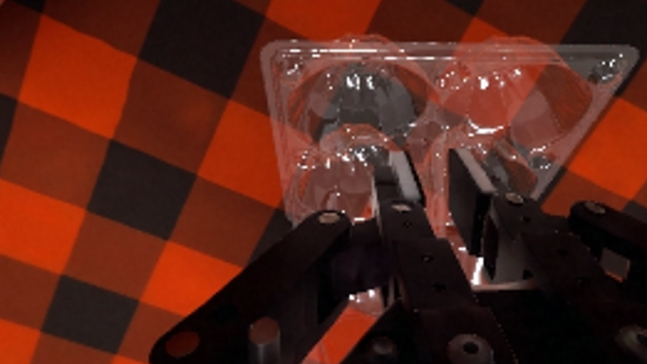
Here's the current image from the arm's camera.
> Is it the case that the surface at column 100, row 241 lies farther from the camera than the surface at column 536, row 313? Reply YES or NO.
YES
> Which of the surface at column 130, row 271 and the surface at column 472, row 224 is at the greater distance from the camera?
I think the surface at column 130, row 271.
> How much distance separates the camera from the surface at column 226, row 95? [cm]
Maybe 20.9 cm.
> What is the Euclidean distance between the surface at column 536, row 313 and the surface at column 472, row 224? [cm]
Straight line: 4.9 cm.
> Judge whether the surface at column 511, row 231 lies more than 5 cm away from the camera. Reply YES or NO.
YES
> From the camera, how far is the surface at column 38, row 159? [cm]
Close to 22.3 cm.
